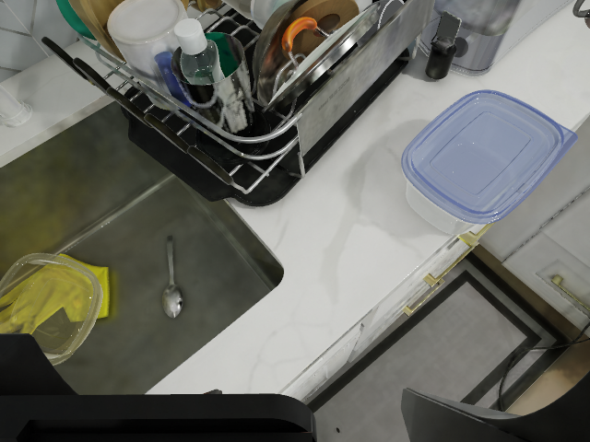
Which direction, left or right, aligns the end effector with the blue lunchbox lid near column 467, row 157?
right
Given the gripper's current pointing direction, how far ahead of the fingertips is the blue lunchbox lid near column 467, row 157? Give it in centimeters.
roughly 26.2 centimetres
how far r the fingers from the spot at column 223, row 172
Give it in centimeters.
roughly 22.4 centimetres
Where does the drying rack near column 328, row 110 sit, left or right, with respect to the gripper?
right
Say how far the tool tip is from the spot at column 176, row 378. Give it in centimeters.
roughly 26.3 centimetres
In the gripper's frame, what is the left/right and up/down move toward the spot at column 273, row 42? Give it in centimeters.
left by 3.6 centimetres, up by 14.4 centimetres
if the hand moves 10 centimetres straight ahead, does it still fall short of the drying rack near column 328, row 110
(Y/N)
Y
